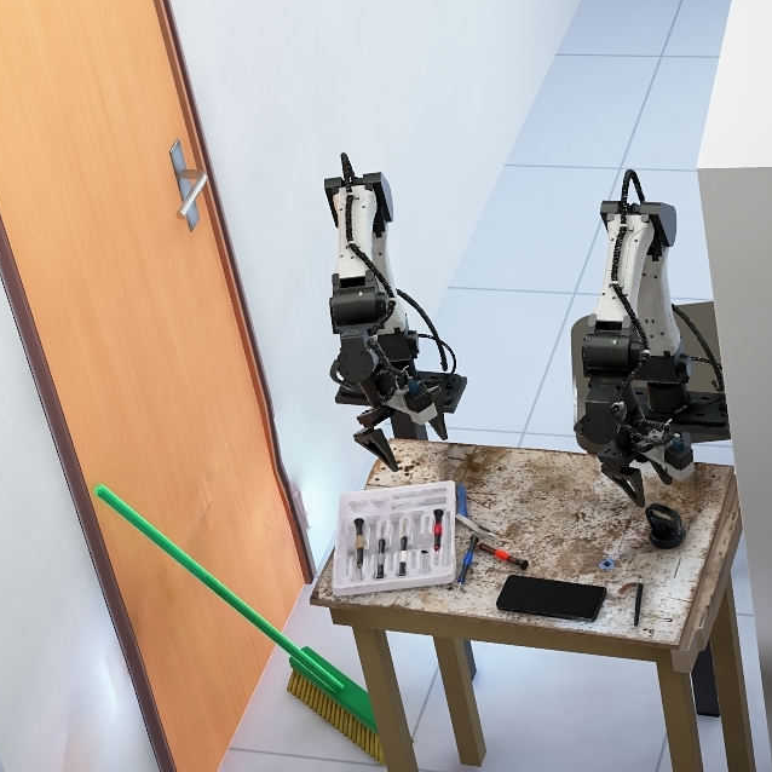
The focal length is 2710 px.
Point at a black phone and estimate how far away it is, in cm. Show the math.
Location: (585, 600)
Opposite edges: (501, 590), (602, 604)
Size in the image = √((602 − 501)² + (604 − 590)²) = 102 px
Physical size ≈ 15.8 cm
Depth = focal length × physical size / size in the image = 2710 × 15.8 / 102 = 419.8 cm
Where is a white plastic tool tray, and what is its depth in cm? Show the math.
Location: (345, 572)
Opposite edges: (335, 545), (453, 531)
Size in the image = √((453 − 335)² + (545 − 531)²) = 119 px
Physical size ≈ 18.6 cm
Depth = focal length × physical size / size in the image = 2710 × 18.6 / 119 = 423.6 cm
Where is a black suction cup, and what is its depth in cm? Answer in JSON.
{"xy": [664, 530], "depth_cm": 413.0}
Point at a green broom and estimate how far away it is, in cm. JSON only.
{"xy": [326, 693], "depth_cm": 491.3}
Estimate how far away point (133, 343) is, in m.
4.450
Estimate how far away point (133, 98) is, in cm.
439.0
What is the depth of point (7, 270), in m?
4.003
